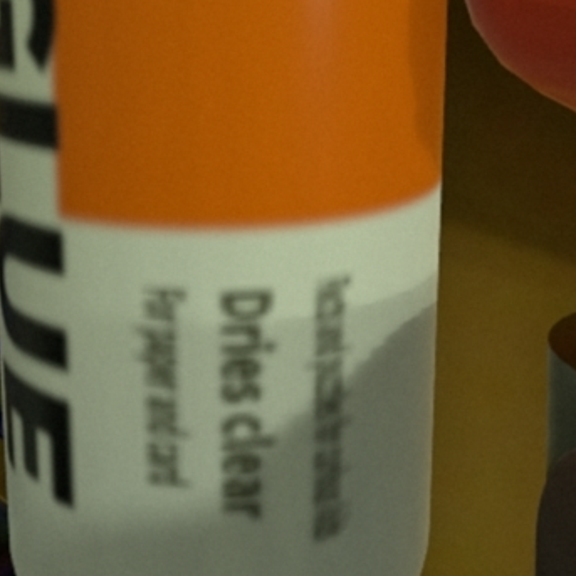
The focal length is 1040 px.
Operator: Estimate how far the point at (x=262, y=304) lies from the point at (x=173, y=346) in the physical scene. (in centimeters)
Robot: 0.7 cm
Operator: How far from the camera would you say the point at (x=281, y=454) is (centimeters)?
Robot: 7.5 cm
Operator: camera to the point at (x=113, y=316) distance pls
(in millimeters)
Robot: 72 mm
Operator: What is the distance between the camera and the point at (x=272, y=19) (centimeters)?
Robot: 6.5 cm
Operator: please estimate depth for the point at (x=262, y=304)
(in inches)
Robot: 2.8 in
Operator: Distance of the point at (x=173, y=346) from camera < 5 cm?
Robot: no
